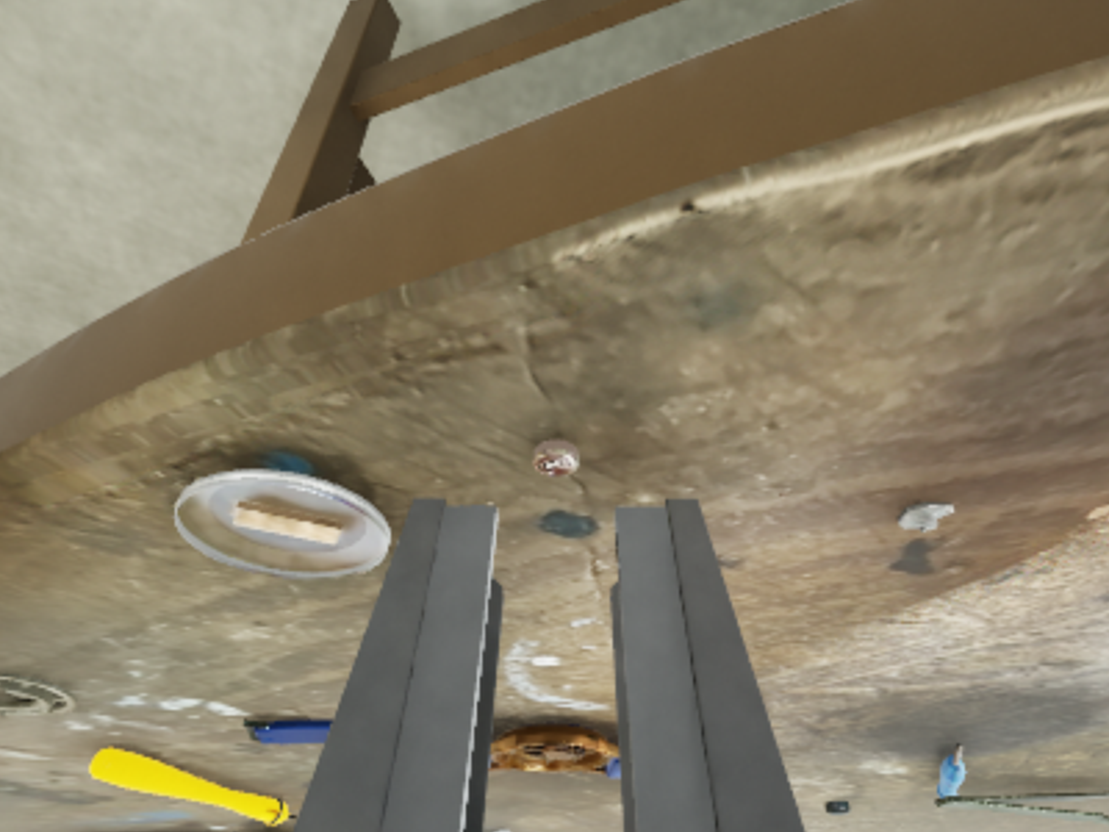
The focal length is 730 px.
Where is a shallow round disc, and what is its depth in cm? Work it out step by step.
Pixel: (328, 517)
Endpoints: (177, 507), (390, 542)
Size in the image = sqrt((390 - 177)^2 + (542 - 507)^2) = 216 px
Real size: about 3.6 cm
Distance = focal length * real size / size in the image = 730 * 3.6 / 216 = 12.2 cm
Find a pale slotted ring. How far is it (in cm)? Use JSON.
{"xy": [15, 708], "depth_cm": 20.8}
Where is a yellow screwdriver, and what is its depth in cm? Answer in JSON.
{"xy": [189, 786], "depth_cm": 26.6}
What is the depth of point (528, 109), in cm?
117.1
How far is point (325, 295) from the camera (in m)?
0.100
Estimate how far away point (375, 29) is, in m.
0.967
